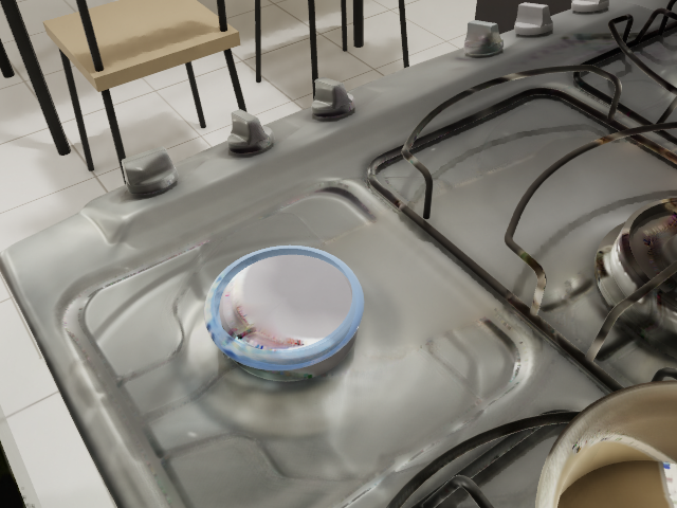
From the camera, how far is the spot at (502, 449)? I need it in inches. Return JSON.
Answer:
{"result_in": 14.6}
Checking: how far is the grate at (458, 478) from my camera right now? I need it in inches. Return JSON.
Answer:
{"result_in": 12.6}
Which sits in front relative to the camera, the chair at (108, 30) or the stove knob at (476, 33)? Return JSON.
Answer:
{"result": "stove knob"}
Need depth of the spot at (397, 169) from the camera. I need it in inches. Return JSON.
Answer:
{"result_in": 22.0}
the depth at the spot at (194, 237)? I need it in inches. Return JSON.
Answer:
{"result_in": 19.8}
Depth of the spot at (288, 370) from the viewer? I need it in inches. Return JSON.
Answer:
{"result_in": 15.6}
